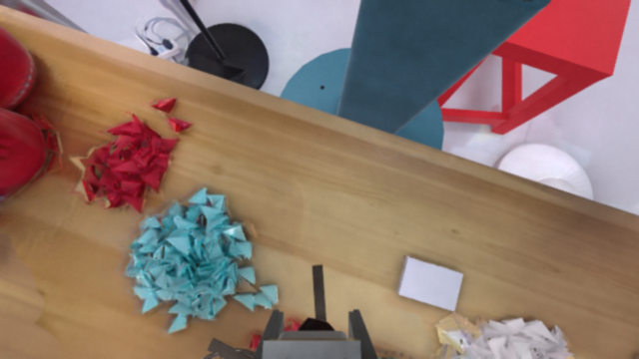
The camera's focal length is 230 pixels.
### I want to know how far point column 297, row 125 is from the camera.
roughly 274 millimeters

### From where this photo was taken, how far away is point column 197, row 334?
roughly 254 millimeters

### Is the white rectangular block at column 418, row 284 less than 120 millimeters from the camera? Reply YES or NO.
NO

